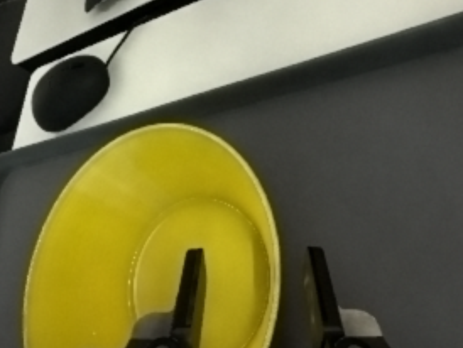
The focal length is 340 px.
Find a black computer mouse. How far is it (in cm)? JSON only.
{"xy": [85, 83], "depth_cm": 33.7}
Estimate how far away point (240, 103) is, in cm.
26.2
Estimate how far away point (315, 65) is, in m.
0.222
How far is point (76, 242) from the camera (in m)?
0.243
